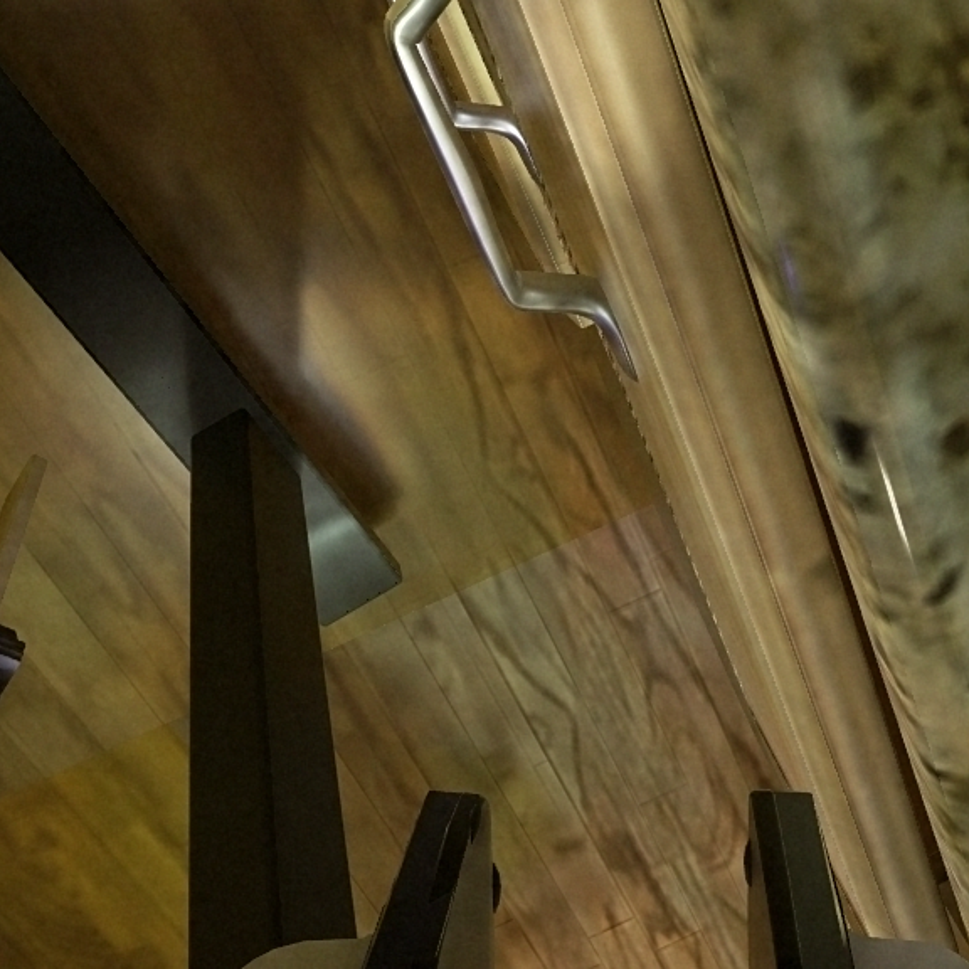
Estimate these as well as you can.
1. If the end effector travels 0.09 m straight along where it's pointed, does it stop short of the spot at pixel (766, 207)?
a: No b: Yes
a
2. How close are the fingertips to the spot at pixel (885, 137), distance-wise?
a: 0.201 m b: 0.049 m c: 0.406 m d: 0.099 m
d
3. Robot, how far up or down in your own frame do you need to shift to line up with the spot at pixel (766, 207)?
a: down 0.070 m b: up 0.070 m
b
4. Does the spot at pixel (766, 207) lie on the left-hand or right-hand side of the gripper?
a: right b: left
a
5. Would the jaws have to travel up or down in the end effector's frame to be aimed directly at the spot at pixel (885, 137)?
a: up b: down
a
